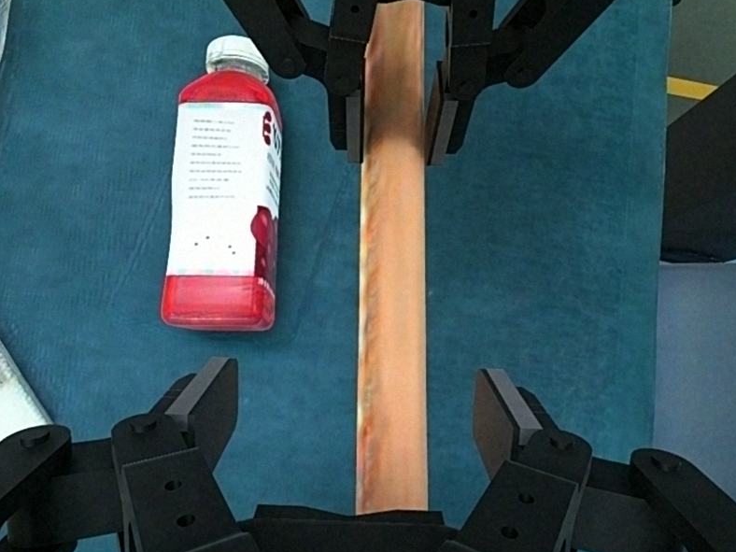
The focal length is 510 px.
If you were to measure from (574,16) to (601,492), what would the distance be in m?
0.131

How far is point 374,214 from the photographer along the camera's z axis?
0.199 meters

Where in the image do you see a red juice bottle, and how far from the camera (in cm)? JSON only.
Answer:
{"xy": [222, 234], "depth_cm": 29.8}

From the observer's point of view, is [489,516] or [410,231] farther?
[410,231]

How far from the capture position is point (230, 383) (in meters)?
0.143

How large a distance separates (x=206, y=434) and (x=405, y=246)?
0.101m

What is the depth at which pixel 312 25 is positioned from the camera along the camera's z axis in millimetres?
173

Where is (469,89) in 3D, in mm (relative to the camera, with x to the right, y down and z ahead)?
(35, -64, 173)

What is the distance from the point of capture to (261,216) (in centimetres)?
30.3

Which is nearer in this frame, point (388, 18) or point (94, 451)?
point (94, 451)

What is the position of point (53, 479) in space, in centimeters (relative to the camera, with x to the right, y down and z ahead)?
(-5.8, 3.8, 9.8)

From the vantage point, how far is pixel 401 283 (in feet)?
0.630

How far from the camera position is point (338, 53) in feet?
0.538

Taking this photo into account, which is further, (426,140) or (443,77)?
(426,140)

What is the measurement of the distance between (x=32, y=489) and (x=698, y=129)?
2.298 feet

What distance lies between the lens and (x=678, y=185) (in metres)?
0.609

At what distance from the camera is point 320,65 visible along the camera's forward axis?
0.571 feet

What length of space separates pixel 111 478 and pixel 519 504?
0.249ft
